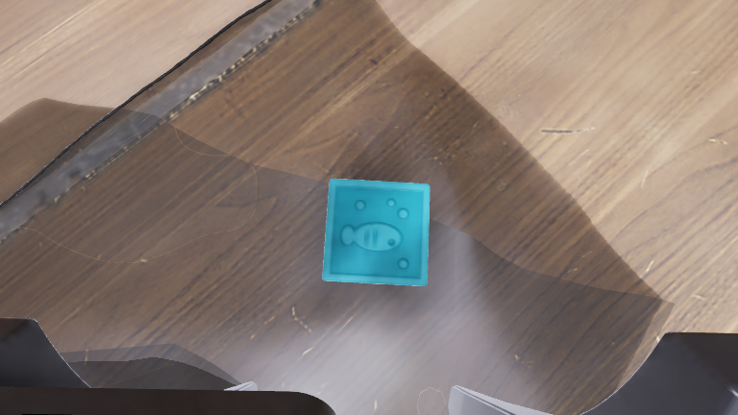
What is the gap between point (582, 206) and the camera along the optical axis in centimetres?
26.8

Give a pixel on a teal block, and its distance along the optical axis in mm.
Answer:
(376,226), 204 mm

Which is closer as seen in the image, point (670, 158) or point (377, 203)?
point (377, 203)

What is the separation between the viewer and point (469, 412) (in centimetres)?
12.7

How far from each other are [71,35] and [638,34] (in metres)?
0.414

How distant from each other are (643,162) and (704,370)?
0.910 ft

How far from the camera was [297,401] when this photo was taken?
0.039 m

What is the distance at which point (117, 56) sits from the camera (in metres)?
0.279

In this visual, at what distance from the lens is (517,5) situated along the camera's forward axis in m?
0.293

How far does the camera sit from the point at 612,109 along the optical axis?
0.280 meters

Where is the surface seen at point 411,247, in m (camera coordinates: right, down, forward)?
(0.022, 0.021, 0.204)

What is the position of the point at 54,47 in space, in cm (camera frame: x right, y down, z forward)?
(-22.4, -11.4, 28.0)

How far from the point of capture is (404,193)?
20.9 centimetres

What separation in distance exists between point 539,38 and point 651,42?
0.275ft

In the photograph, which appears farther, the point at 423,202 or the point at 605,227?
the point at 605,227

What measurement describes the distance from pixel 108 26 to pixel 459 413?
333mm

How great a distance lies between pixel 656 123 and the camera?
279 mm

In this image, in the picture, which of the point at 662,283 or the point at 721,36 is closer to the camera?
the point at 662,283
